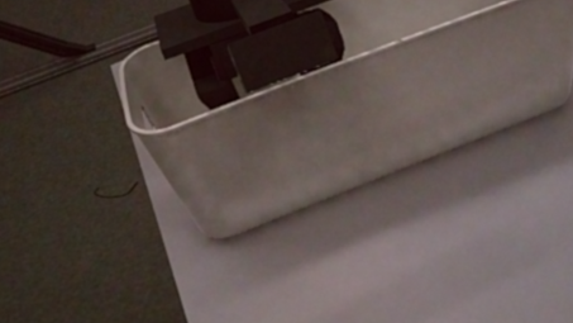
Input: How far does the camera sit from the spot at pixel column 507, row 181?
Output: 37.6 cm
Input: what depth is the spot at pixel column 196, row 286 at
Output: 37.7 cm
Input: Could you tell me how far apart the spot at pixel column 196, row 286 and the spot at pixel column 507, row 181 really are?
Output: 19.1 cm
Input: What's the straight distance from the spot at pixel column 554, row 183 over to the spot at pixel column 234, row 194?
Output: 18.4 cm
